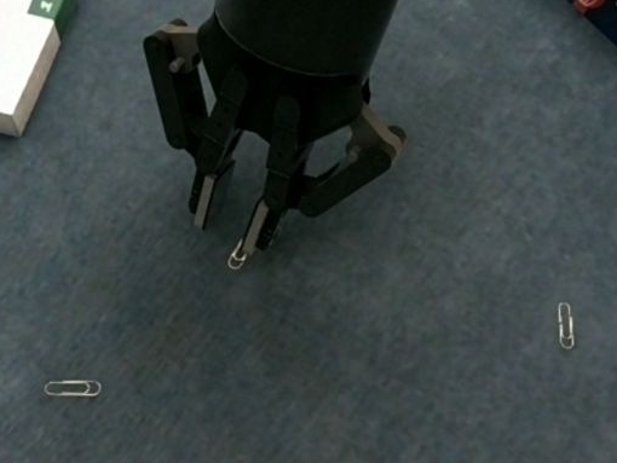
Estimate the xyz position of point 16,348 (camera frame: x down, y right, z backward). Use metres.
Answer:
(0.061, -0.153, -0.428)

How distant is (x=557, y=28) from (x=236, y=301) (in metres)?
0.305

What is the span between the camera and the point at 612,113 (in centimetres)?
55.0

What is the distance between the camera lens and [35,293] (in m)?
0.443

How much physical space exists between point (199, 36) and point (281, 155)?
0.216 ft

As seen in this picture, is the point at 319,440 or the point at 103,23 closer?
the point at 319,440

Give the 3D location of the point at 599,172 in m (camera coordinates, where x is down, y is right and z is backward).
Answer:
(-0.038, 0.186, -0.527)

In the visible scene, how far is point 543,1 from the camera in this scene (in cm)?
58.5

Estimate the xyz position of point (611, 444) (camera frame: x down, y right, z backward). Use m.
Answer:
(0.116, 0.165, -0.450)

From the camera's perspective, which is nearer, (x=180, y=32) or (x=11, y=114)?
(x=180, y=32)

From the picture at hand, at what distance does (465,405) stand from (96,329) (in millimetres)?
203

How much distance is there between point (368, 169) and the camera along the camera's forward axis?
37.5 centimetres

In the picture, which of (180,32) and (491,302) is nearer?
(180,32)

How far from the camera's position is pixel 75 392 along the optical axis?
0.423 m

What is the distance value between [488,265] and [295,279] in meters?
0.116

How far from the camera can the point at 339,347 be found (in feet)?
1.485

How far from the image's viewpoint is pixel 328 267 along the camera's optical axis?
472 millimetres

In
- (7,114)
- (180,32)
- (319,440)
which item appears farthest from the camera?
(7,114)

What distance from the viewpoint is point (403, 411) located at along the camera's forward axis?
1.450 feet

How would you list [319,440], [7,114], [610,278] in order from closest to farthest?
[319,440] → [7,114] → [610,278]

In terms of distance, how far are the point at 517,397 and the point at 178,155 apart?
0.785 feet

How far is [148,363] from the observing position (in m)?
0.434

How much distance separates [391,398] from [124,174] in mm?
200
